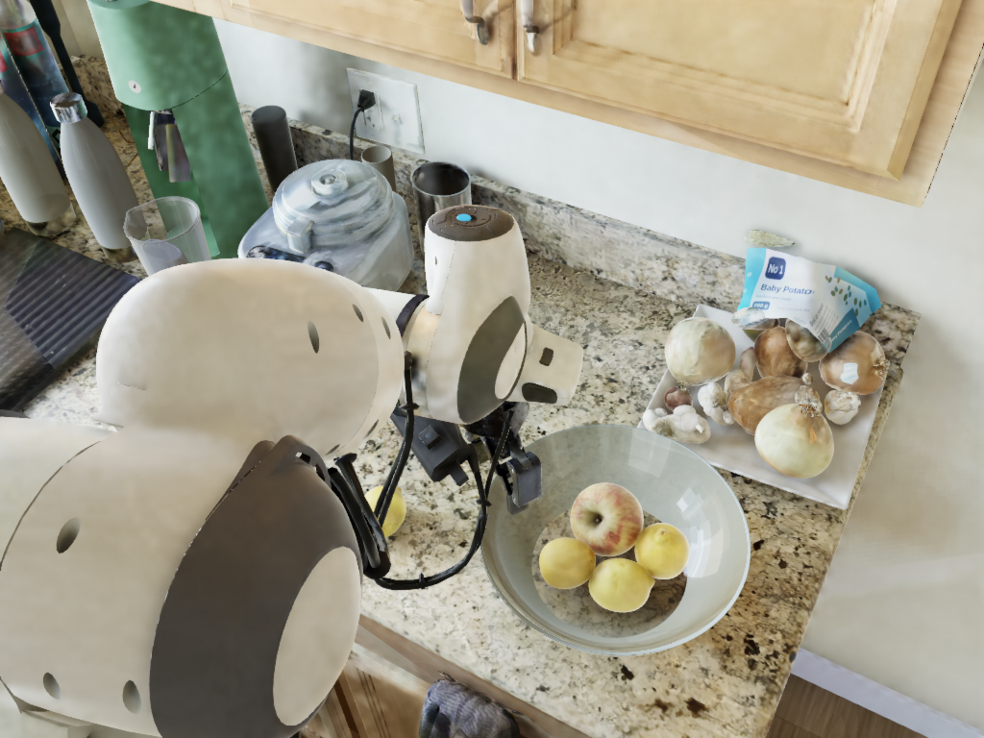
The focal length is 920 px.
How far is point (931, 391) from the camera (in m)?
1.281
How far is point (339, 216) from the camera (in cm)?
128.6
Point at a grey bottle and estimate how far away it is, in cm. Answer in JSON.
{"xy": [36, 167], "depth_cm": 145.8}
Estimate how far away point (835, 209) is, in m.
1.167
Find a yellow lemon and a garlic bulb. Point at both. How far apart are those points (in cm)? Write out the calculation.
Yellow lemon: at (575, 568), depth ≈ 101.5 cm
Garlic bulb: at (717, 401), depth ≈ 118.7 cm
Offset in the image plane ≈ 26.7 cm
Depth offset = 118.7 - 101.5 = 17.2 cm
Total distance = sqrt(offset in the image plane^2 + depth offset^2) = sqrt(26.7^2 + 17.2^2) = 31.8 cm
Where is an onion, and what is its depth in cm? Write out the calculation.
Position in the image: (689, 356)
Opposite edges: (666, 361), (733, 339)
Span in pixels = sqrt((733 - 666)^2 + (361 - 339)^2) = 71 px
True span ≈ 9.1 cm
Distance from the camera = focal length * true span / span in pixels = 920 * 9.1 / 71 = 117.9 cm
